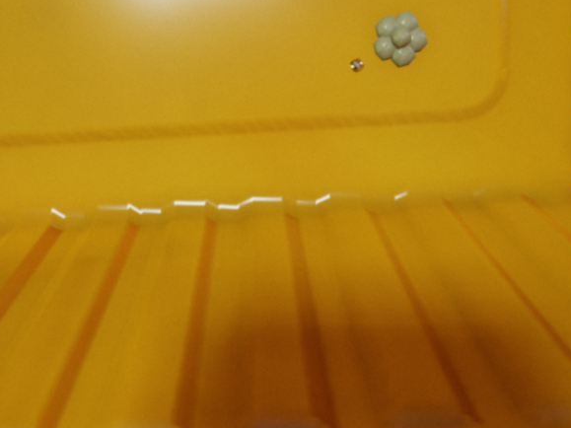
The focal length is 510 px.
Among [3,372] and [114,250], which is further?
[114,250]

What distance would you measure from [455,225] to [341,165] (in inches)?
0.91

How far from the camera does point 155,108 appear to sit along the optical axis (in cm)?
9.5

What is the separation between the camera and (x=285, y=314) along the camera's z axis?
70 millimetres

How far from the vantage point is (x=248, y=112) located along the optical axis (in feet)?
0.315

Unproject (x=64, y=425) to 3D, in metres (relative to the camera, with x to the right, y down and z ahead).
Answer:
(-0.024, 0.023, 0.055)

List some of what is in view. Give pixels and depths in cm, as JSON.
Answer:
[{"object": "small flower-shaped earring", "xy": [401, 30], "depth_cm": 9.3}]

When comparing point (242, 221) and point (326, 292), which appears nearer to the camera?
point (326, 292)

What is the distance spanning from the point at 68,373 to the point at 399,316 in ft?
0.140

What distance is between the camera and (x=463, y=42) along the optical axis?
0.316 feet

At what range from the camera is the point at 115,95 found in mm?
94

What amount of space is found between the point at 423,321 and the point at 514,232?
31 millimetres

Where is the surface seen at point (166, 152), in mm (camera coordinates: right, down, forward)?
(-23, -12, 97)

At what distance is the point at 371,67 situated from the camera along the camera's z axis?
0.315 ft

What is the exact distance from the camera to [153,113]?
0.312 feet

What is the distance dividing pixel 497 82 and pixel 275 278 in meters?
0.057

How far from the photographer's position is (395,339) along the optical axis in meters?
0.065
